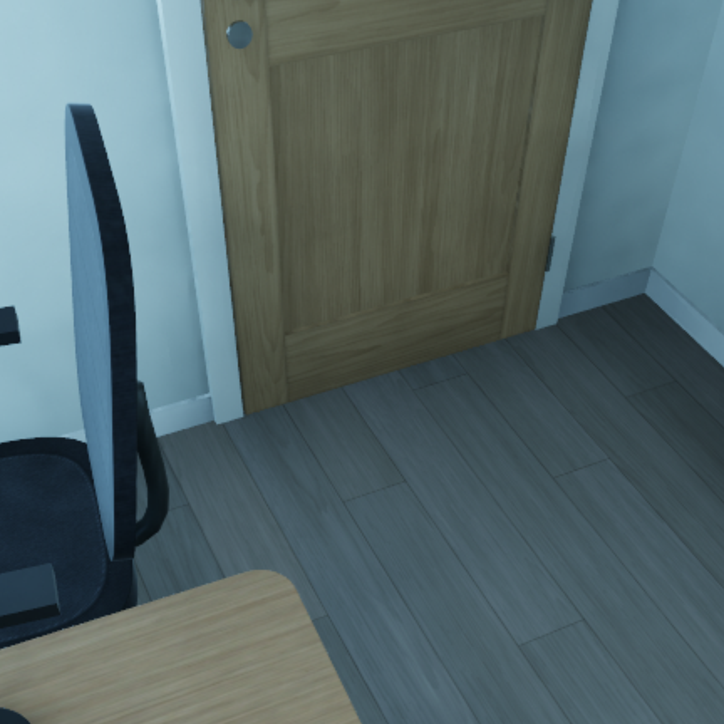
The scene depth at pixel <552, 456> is 8.1 feet.
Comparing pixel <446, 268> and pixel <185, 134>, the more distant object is pixel <446, 268>.
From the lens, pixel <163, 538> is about 7.4 feet away.
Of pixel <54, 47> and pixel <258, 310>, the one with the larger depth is pixel <258, 310>.
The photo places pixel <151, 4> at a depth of 6.4 feet.
